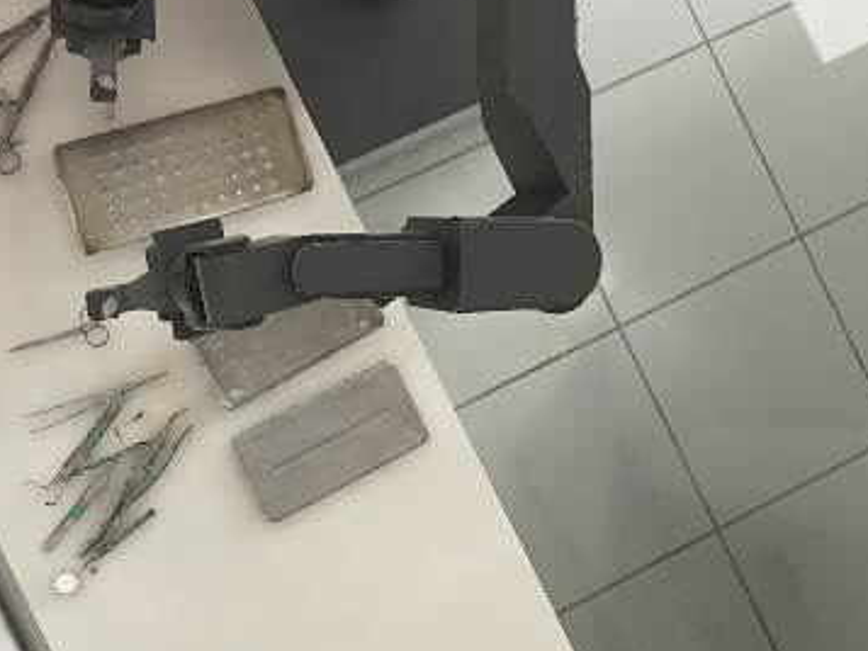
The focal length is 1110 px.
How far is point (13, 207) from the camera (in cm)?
118.6
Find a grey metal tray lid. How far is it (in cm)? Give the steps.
Location: (278, 470)
Edge pixels: (250, 481), (412, 398)
Apparent size = √((412 − 250)² + (481 − 398)²) = 182 px
True size ≈ 20.0 cm
Depth = focal length × true size ÷ apparent size = 1110 × 20.0 ÷ 182 = 122.0 cm
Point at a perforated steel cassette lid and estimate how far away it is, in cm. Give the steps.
Location: (91, 234)
Edge pixels: (65, 203), (298, 134)
Apparent size = √((298 − 65)² + (203 − 134)²) = 243 px
True size ≈ 26.7 cm
Depth = focal length × true size ÷ apparent size = 1110 × 26.7 ÷ 243 = 122.0 cm
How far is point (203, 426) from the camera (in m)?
1.202
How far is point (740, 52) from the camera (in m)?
2.282
